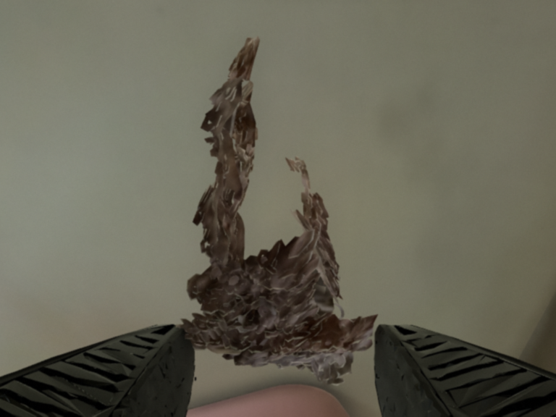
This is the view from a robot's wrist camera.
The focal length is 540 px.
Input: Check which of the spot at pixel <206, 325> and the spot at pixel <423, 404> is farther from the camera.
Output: The spot at pixel <206, 325>.
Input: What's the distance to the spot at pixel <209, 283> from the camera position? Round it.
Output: About 0.08 meters.
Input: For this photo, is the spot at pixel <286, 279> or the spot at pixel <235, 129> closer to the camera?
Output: The spot at pixel <286, 279>.
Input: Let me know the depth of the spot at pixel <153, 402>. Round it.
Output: About 0.07 meters.
